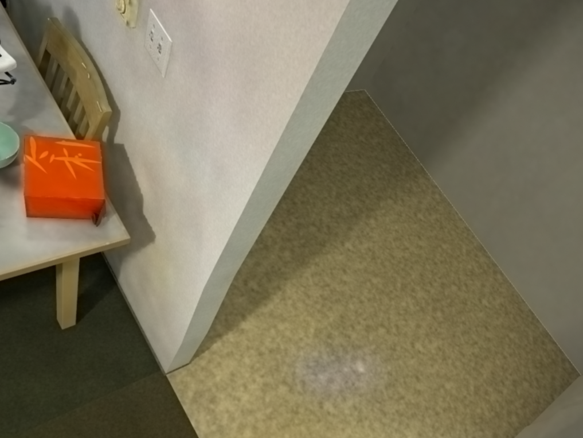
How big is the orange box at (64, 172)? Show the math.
Physical span ≈ 23.2 cm
Edge pixels: (64, 218), (65, 139)
Span in pixels = √((65 - 64)² + (218 - 139)²) = 79 px
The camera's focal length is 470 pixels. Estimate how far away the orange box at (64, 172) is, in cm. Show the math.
Depth = focal length × physical span / span in pixels = 470 × 23.2 / 79 = 138.0 cm
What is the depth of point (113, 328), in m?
2.032
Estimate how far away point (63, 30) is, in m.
1.522
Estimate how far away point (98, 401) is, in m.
1.869
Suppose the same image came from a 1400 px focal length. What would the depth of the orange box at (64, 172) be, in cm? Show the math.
Depth = focal length × physical span / span in pixels = 1400 × 23.2 / 79 = 411.1 cm
